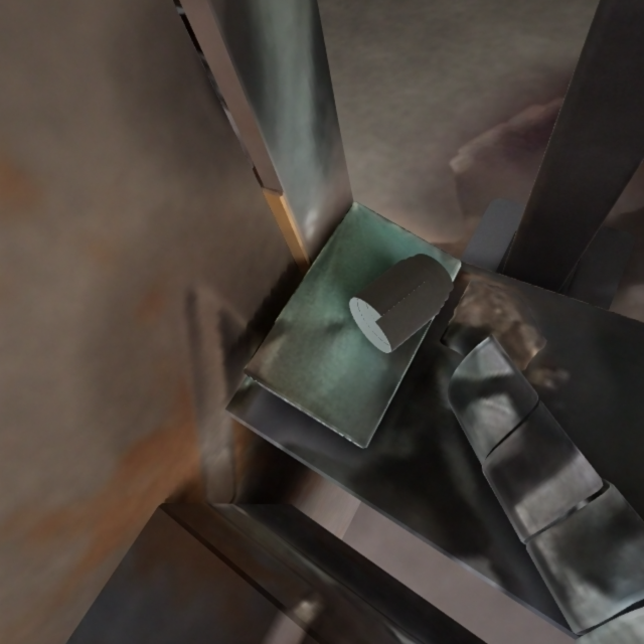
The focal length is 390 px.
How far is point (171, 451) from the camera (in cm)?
20.7
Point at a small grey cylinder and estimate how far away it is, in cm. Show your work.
Position in the image: (390, 304)
Edges: (362, 332), (442, 266)
Apparent span = sqrt((442 - 362)^2 + (332 - 266)^2) = 104 px
Physical span ≈ 5.3 cm
Depth = focal length * physical span / apparent span = 390 * 5.3 / 104 = 19.9 cm
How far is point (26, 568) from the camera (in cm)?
15.6
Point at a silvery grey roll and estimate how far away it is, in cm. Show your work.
Position in the image: (538, 464)
Edges: (509, 520), (596, 473)
Apparent span = sqrt((596 - 509)^2 + (520 - 473)^2) = 99 px
Physical span ≈ 3.9 cm
Depth = focal length * physical span / apparent span = 390 * 3.9 / 99 = 15.4 cm
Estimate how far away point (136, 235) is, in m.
0.139
